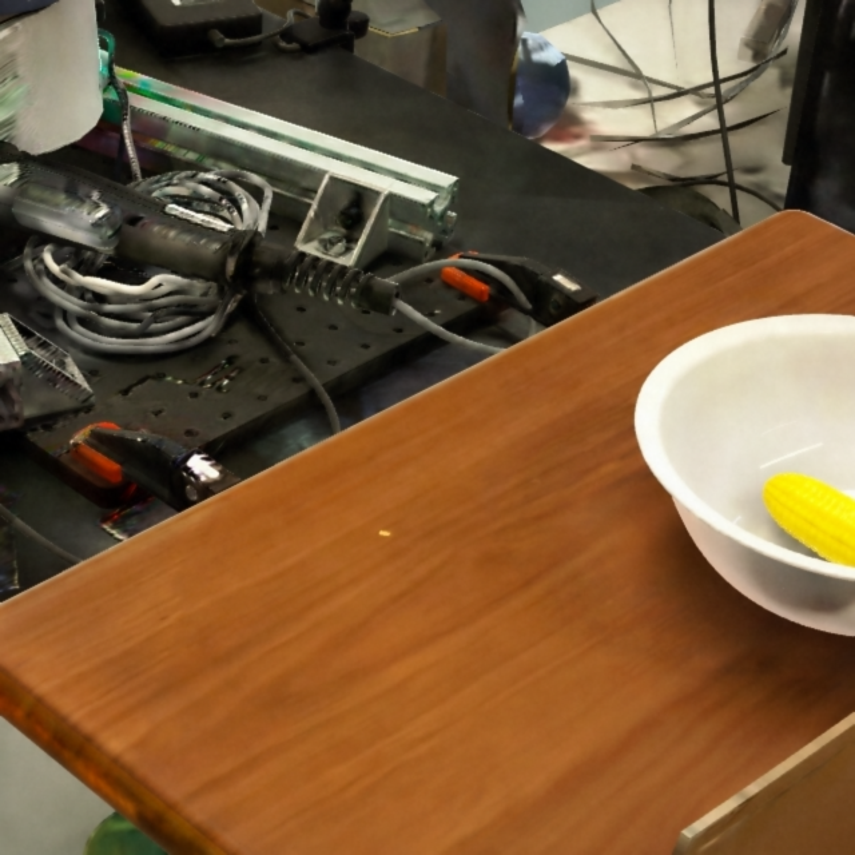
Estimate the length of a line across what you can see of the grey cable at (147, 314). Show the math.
Actual size ≈ 10.0 cm
Edges: (32, 283), (213, 332)
Apparent size = √((213 − 32)² + (332 − 283)²) = 188 px
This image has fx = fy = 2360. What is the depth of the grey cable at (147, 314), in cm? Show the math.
Distance = focal length × actual size / apparent size = 2360 × 10.0 / 188 = 125.5 cm
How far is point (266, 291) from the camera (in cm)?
126.8
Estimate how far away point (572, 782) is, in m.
0.952
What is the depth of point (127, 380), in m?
1.233
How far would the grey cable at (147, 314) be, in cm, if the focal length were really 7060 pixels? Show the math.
Distance = focal length × actual size / apparent size = 7060 × 10.0 / 188 = 375.5 cm
